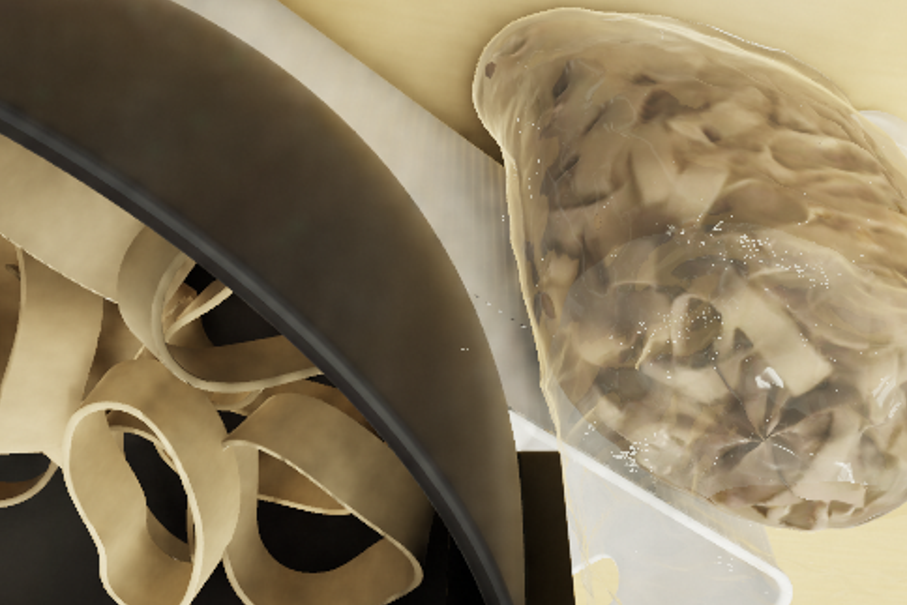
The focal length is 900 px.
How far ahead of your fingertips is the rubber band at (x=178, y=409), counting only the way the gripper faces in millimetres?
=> 18
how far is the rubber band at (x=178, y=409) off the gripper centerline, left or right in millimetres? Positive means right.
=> -52
